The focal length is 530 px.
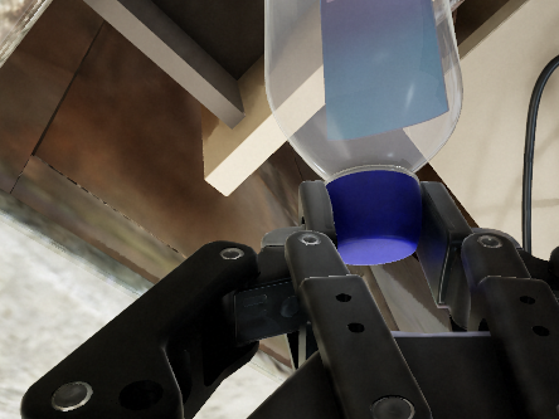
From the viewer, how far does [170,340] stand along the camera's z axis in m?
0.10

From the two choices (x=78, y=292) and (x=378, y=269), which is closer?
(x=78, y=292)

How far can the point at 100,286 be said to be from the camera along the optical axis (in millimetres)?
295

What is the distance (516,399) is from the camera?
8.0 cm

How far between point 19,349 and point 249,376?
5.51 inches

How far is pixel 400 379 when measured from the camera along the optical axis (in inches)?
3.04

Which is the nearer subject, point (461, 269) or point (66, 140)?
point (461, 269)

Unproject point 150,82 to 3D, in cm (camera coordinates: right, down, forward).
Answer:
(-15.7, -15.5, 65.5)

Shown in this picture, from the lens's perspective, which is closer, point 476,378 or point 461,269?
point 476,378

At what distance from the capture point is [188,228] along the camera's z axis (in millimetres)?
462

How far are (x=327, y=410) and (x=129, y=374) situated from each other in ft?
0.10

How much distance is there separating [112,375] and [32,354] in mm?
265

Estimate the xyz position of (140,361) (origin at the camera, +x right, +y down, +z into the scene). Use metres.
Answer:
(-0.023, 0.025, 0.087)

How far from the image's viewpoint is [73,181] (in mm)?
377

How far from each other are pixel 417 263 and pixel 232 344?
3.922ft

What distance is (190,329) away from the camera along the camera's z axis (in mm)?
102

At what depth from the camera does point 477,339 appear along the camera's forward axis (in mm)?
97
